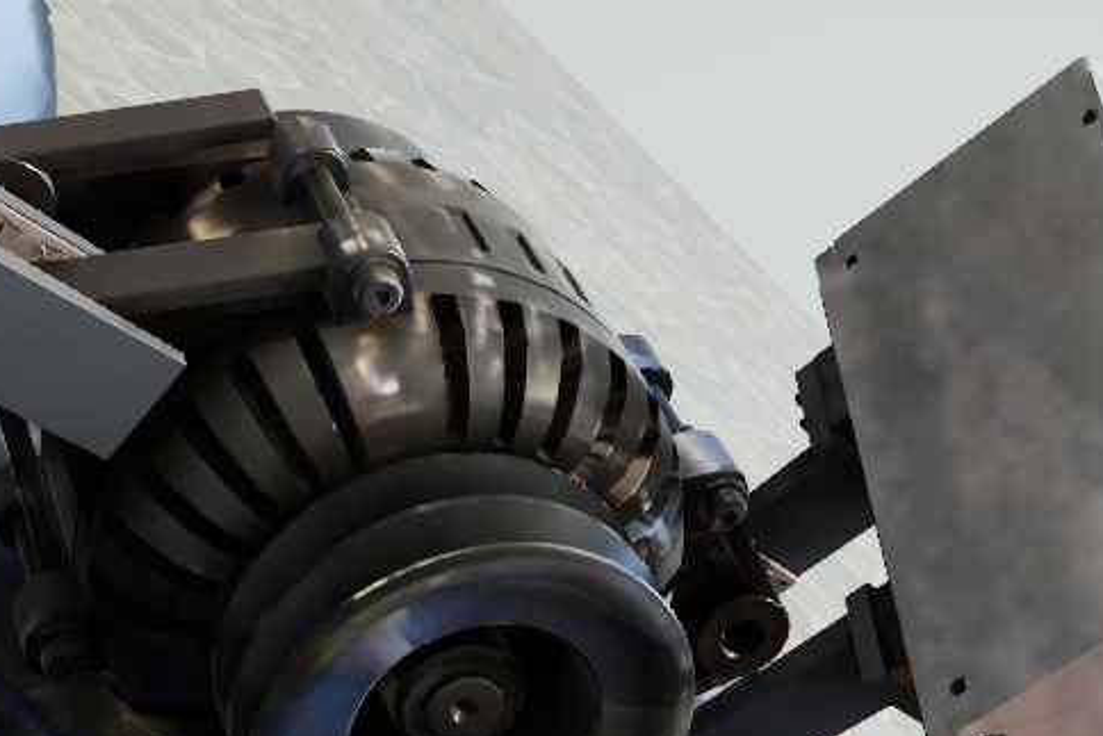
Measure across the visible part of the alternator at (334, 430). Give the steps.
Physical size ≈ 13.5 cm
Edge pixels: (111, 691), (519, 214)
Size in pixels = √((519 − 111)² + (691 − 214)²) = 628 px
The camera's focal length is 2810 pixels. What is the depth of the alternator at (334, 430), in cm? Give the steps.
Depth = focal length × physical size ÷ size in pixels = 2810 × 13.5 ÷ 628 = 60.4 cm
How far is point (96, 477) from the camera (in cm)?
57.1
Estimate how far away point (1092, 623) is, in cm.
56.4
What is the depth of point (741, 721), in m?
0.643
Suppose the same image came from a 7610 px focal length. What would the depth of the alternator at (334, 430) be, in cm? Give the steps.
Depth = focal length × physical size ÷ size in pixels = 7610 × 13.5 ÷ 628 = 163.6 cm
